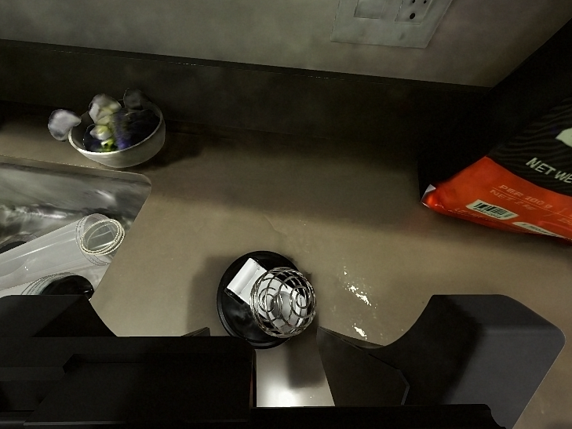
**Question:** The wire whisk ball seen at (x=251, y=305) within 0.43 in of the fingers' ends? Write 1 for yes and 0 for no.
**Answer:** 0

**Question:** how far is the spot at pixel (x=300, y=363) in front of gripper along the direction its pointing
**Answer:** 3.5 cm.

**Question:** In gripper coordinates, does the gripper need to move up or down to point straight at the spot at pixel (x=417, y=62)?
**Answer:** Up.

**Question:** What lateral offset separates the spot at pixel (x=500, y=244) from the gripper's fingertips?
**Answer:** Right 30.9 cm.

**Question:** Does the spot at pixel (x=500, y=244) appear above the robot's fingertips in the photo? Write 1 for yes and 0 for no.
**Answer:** 1.

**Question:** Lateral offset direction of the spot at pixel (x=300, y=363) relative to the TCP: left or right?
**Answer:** Right.

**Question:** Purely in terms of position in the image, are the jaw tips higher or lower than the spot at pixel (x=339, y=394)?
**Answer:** Higher.

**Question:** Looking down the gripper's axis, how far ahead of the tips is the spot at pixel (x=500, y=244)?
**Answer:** 13.0 cm.

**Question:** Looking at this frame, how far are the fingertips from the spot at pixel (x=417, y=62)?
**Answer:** 36.8 cm.

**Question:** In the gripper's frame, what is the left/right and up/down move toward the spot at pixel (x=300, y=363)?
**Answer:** Right 3.5 cm / down 8.3 cm.

